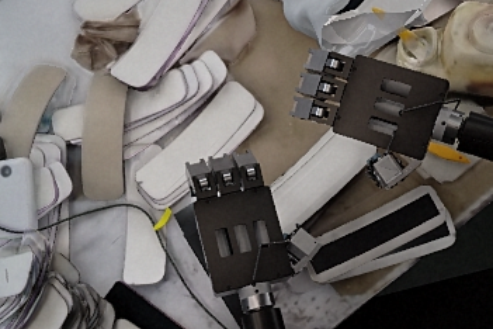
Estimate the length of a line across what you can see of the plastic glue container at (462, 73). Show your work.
Real size ≈ 14.2 cm
Opposite edges: (459, 91), (471, 1)
Size in pixels = √((471 - 459)² + (91 - 1)²) = 91 px
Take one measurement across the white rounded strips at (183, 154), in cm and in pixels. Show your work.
Real size ≈ 24.6 cm
Opposite edges: (146, 192), (248, 91)
Size in pixels = √((248 - 146)² + (192 - 91)²) = 144 px
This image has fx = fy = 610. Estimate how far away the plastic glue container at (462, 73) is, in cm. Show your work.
Distance from the camera = focal length · real size / size in pixels = 610 · 14.2 / 91 = 95.2 cm
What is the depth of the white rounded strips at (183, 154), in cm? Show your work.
Distance from the camera = focal length · real size / size in pixels = 610 · 24.6 / 144 = 104.2 cm
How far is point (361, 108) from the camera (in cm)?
76.3
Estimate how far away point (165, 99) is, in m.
1.07
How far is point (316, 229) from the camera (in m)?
1.02
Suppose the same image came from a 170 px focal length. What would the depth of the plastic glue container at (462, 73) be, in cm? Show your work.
Distance from the camera = focal length · real size / size in pixels = 170 · 14.2 / 91 = 26.5 cm
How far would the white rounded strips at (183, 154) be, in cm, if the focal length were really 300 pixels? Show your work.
Distance from the camera = focal length · real size / size in pixels = 300 · 24.6 / 144 = 51.2 cm
